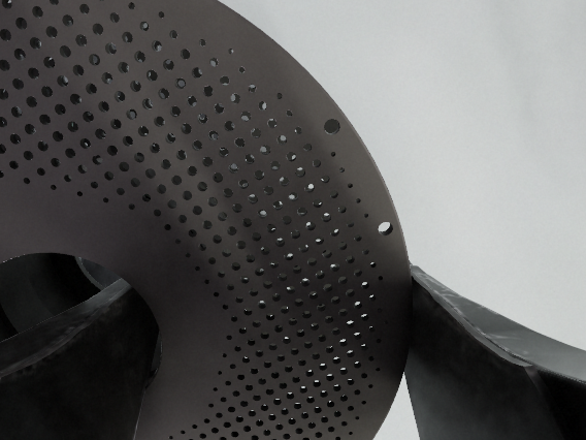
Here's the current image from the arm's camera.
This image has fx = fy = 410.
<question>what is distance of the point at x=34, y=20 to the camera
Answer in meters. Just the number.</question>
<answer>0.090</answer>
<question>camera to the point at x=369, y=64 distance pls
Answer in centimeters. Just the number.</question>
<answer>19.7</answer>
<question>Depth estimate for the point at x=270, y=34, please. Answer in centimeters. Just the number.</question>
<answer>18.6</answer>
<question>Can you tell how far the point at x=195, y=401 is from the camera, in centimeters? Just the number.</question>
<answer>12.8</answer>
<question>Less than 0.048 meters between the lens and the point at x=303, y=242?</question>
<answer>no</answer>
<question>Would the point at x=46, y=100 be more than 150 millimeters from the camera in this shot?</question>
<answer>no</answer>
